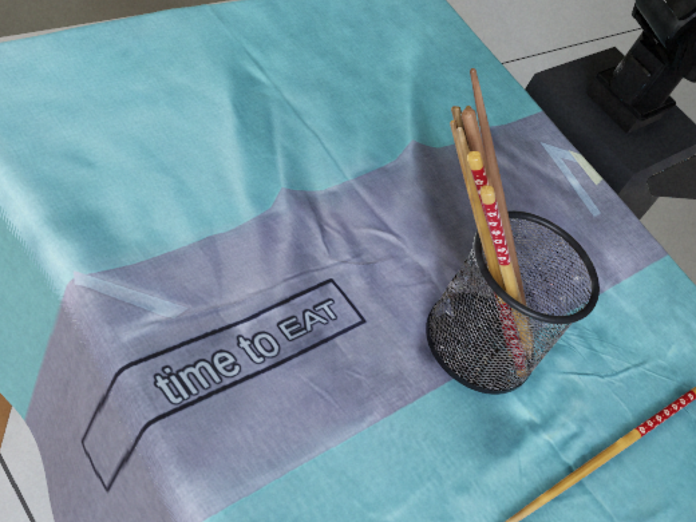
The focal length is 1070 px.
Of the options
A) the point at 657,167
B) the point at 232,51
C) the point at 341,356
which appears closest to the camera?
the point at 341,356

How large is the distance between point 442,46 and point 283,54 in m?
0.17

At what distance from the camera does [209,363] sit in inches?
27.42

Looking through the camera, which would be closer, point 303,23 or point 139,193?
point 139,193

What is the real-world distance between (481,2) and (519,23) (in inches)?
4.04

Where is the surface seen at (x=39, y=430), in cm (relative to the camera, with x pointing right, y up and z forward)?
(-22.9, -12.5, 81.2)

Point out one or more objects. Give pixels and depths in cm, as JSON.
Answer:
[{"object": "wooden chopstick", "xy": [513, 519], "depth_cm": 69.9}, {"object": "black mesh cup", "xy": [471, 368], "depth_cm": 77.0}]

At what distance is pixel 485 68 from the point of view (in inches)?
39.78

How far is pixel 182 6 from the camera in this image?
6.776ft

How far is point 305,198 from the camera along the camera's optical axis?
2.680 feet

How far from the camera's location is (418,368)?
29.74 inches

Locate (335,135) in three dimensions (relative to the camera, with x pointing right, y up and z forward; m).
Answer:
(-0.010, 0.103, 0.876)

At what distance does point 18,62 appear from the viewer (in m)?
0.80

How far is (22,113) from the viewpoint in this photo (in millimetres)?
770

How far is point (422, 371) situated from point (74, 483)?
0.826ft

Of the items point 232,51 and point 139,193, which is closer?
point 139,193

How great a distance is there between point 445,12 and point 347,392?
0.47 metres

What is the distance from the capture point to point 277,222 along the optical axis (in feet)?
2.59
